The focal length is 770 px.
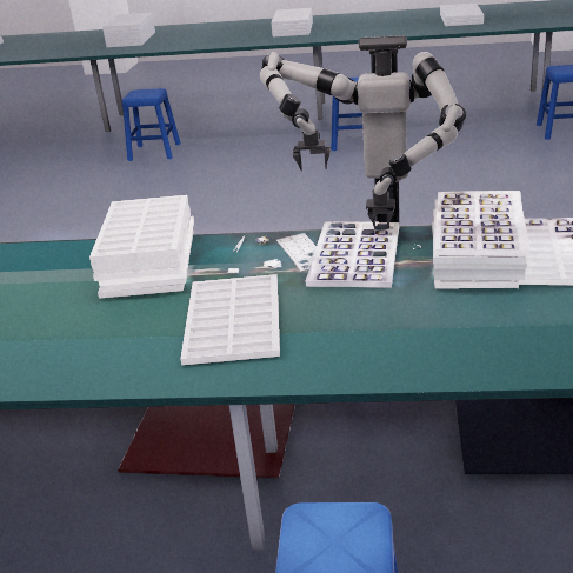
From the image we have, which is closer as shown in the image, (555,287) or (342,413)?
(555,287)

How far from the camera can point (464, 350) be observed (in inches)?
85.07

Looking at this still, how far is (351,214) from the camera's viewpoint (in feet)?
14.968

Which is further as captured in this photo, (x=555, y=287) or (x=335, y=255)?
(x=335, y=255)

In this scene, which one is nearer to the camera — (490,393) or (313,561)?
(313,561)

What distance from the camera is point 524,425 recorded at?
9.212 ft

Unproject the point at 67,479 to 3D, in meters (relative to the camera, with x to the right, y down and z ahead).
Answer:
(-0.792, 0.699, 2.825)

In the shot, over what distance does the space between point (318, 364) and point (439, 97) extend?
1.165 meters

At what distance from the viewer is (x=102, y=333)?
94.83 inches

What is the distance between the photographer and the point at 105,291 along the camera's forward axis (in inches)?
101.95

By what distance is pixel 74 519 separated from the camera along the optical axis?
2.650 metres

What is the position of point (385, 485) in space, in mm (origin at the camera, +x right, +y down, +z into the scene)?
(339, 682, 2643)

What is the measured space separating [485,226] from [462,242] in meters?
0.140

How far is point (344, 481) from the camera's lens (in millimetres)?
2677

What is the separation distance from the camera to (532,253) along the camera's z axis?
2.582 m

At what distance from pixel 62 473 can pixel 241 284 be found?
1.002m

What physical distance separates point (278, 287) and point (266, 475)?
684 mm

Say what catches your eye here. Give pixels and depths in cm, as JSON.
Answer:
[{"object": "white tray", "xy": [252, 314], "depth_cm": 239.3}]
